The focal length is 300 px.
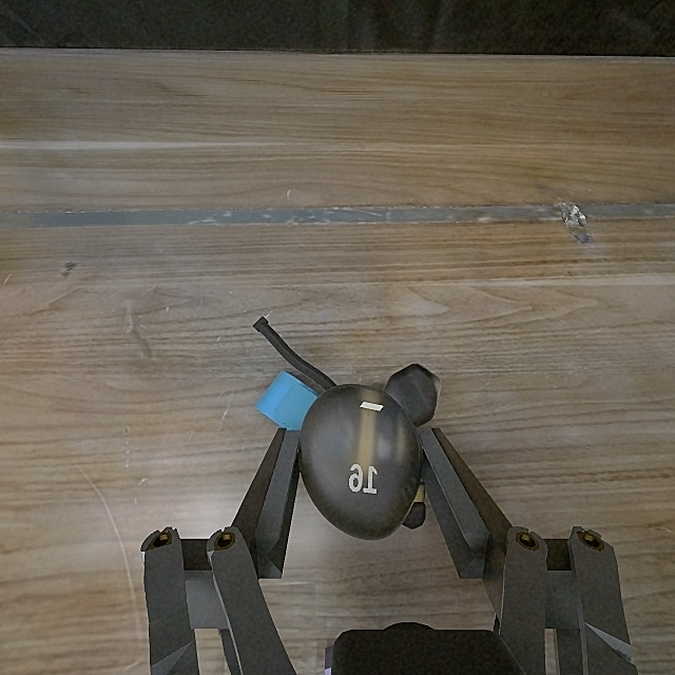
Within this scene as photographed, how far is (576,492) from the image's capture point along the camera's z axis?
206mm

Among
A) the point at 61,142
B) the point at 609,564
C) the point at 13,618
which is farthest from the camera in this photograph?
the point at 61,142

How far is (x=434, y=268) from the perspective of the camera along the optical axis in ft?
0.885

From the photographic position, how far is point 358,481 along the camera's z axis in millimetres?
133

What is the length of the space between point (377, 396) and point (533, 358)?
16.6 cm

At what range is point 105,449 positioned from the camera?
20.9cm

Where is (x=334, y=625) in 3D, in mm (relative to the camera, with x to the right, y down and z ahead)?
(-2, 170, 177)

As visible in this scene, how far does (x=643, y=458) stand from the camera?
215mm

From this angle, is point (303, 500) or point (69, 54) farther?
point (69, 54)

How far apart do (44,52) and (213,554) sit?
1.973 ft

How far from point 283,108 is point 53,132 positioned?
0.246m

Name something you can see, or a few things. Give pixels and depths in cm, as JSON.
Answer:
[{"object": "black tape measure", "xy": [363, 482], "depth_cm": 13.3}]

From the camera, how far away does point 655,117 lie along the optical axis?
0.352 meters

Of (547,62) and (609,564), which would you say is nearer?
(609,564)

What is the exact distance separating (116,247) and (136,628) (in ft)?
0.917

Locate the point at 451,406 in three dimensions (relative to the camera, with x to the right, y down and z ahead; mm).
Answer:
(86, 52, 225)

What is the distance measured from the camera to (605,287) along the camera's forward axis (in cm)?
26.6

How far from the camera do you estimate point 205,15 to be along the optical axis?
0.351m
